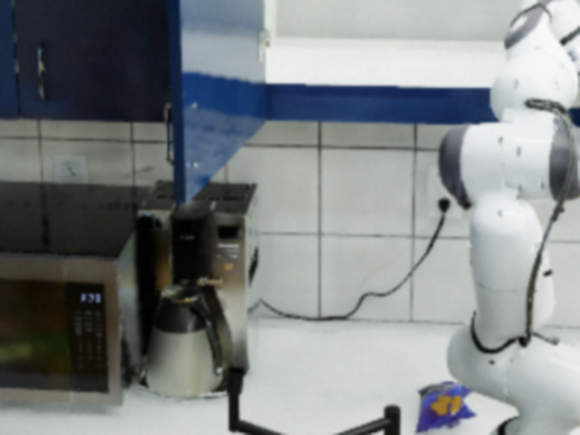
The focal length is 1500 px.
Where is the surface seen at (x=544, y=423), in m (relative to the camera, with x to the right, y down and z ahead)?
(0.364, 0.295, 2.162)

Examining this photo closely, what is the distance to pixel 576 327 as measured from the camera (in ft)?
10.766

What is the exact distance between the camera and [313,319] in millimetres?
3243

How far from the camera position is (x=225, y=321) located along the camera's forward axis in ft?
10.207

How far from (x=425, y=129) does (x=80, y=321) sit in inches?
32.76

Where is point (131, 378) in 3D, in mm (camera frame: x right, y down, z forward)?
(-312, 317, 2993)

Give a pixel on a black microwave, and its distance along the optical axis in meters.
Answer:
[47,288], 2.844 meters

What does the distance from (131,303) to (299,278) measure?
47.5 cm

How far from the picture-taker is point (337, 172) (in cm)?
320.0

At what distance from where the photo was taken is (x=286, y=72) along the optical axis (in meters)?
2.846

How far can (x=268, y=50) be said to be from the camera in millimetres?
2936

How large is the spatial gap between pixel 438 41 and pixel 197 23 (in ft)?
2.663

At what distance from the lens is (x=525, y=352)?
7.127 ft

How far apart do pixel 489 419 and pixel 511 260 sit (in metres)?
0.940

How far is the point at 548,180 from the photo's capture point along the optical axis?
2038 mm

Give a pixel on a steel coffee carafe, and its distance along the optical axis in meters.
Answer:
(178, 327), 2.943 meters
